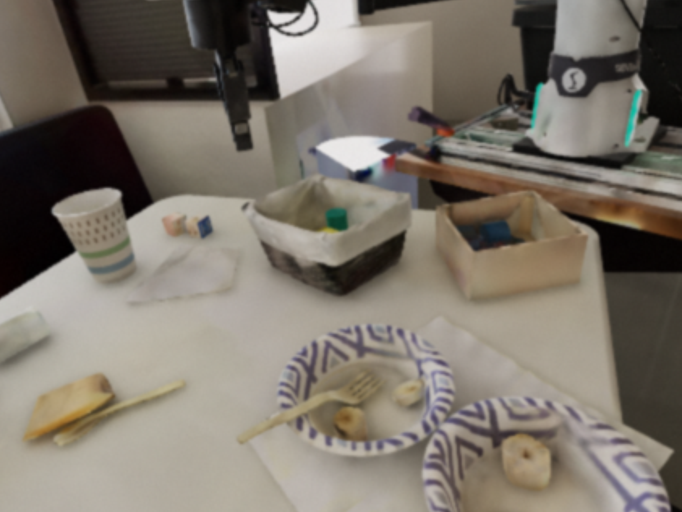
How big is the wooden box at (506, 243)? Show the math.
Real size ≈ 16.8 cm
Edge pixels: (441, 255), (584, 231)
Size in pixels = sqrt((584 - 441)^2 + (255 - 231)^2) = 145 px
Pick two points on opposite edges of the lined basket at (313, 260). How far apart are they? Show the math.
Real size ≈ 20.6 cm
Edge pixels: (246, 217), (402, 251)
Size in pixels = sqrt((402 - 246)^2 + (251 - 217)^2) = 160 px
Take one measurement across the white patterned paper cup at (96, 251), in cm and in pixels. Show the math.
Real size ≈ 13.5 cm
Edge pixels: (84, 191), (104, 285)
Size in pixels = sqrt((104 - 84)^2 + (285 - 191)^2) = 96 px
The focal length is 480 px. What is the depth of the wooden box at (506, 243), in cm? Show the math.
Distance = focal length * real size / size in pixels = 480 * 16.8 / 145 = 55.6 cm
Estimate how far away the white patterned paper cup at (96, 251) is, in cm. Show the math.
Distance = focal length * real size / size in pixels = 480 * 13.5 / 96 = 67.5 cm
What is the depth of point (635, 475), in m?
0.314
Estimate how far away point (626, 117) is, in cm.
69.7
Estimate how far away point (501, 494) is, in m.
0.345
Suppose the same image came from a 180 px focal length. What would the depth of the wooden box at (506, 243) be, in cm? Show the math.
Distance = focal length * real size / size in pixels = 180 * 16.8 / 145 = 20.9 cm
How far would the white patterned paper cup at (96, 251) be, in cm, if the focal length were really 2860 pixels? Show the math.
Distance = focal length * real size / size in pixels = 2860 * 13.5 / 96 = 402.2 cm
